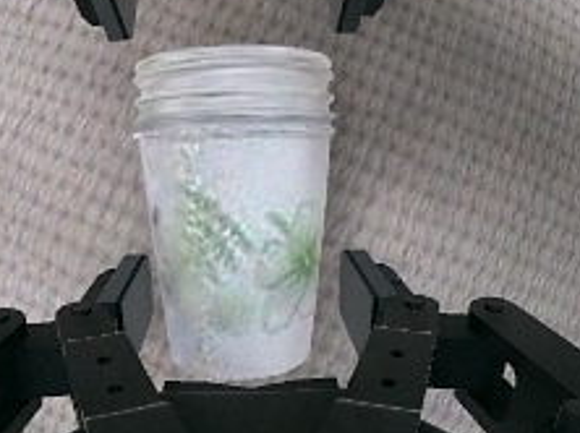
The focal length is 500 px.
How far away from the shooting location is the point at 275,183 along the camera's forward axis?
146 mm

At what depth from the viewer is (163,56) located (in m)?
0.141

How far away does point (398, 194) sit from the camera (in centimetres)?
21.6

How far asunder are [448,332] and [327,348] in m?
0.112

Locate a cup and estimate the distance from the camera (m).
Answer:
(275, 95), 0.141 m

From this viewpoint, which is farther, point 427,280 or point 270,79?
point 427,280

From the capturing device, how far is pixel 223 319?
0.152 m

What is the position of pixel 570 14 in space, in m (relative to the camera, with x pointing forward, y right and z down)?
(0.226, 0.158, -0.103)

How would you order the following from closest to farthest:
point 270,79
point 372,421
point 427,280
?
point 372,421 < point 270,79 < point 427,280

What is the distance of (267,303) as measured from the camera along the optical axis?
153 millimetres

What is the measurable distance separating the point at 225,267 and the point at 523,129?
16.3 centimetres

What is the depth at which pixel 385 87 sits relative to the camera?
0.704 feet

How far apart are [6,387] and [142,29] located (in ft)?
0.543

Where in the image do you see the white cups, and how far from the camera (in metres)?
[241,254], 0.147 metres

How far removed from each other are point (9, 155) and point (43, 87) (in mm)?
35

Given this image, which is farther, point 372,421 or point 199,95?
point 199,95

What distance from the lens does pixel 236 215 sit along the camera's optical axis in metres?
0.144

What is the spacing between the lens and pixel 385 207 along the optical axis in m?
0.215

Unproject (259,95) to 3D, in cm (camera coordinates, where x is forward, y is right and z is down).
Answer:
(13.9, -0.8, -3.5)
